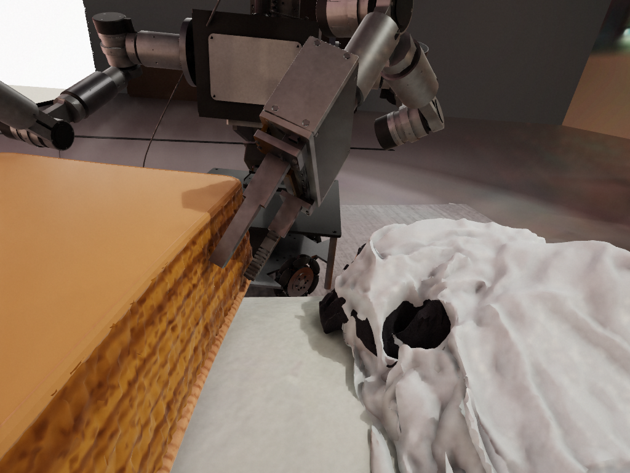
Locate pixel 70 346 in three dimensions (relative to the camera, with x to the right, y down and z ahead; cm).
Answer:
(-9.5, 4.3, 13.1)

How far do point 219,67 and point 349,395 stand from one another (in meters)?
0.78

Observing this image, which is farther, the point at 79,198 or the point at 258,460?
the point at 79,198

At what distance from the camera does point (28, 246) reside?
0.20 m

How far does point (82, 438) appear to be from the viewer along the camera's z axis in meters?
0.13

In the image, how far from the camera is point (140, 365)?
173 mm

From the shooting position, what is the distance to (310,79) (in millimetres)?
250

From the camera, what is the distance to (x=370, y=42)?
323 millimetres

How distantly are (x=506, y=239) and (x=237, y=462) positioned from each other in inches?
12.76

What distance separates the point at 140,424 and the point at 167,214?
0.14 meters

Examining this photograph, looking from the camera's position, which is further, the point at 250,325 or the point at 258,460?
the point at 250,325

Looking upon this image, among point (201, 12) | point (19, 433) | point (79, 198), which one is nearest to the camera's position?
point (19, 433)

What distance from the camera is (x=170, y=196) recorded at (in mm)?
292

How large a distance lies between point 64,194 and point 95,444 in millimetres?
214

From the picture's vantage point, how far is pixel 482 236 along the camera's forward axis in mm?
375

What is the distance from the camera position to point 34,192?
10.71 inches

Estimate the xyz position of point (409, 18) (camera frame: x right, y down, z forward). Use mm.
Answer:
(103, -238, 369)
